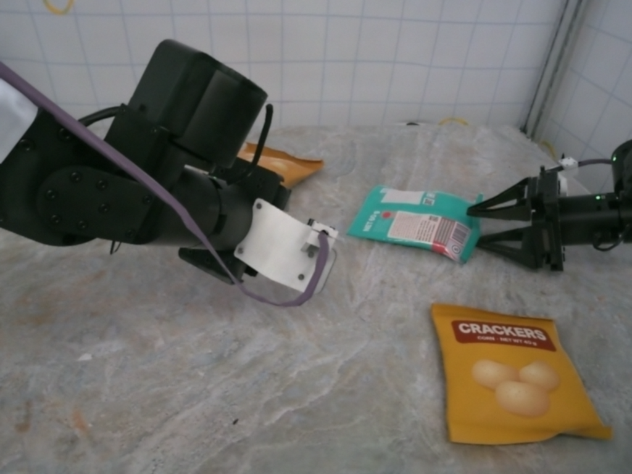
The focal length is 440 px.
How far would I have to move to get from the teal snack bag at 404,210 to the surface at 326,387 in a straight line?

28.8 centimetres

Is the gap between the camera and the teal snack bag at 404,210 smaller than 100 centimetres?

yes

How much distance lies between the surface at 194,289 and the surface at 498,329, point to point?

32.1 centimetres

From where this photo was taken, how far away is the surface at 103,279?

49.7 centimetres

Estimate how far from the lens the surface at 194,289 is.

49.0 centimetres

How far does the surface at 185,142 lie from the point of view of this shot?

26.6 centimetres

